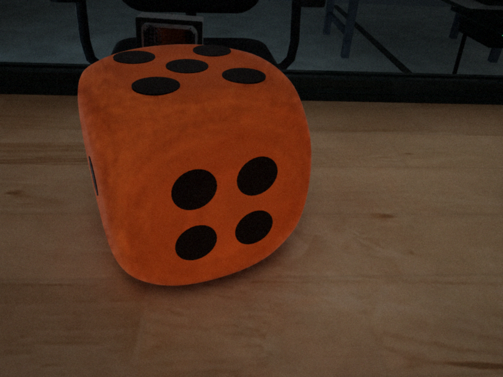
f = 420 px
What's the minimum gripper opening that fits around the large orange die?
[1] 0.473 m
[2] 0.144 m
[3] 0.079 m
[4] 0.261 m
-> 3
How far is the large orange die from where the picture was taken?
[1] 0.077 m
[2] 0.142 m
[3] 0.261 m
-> 2
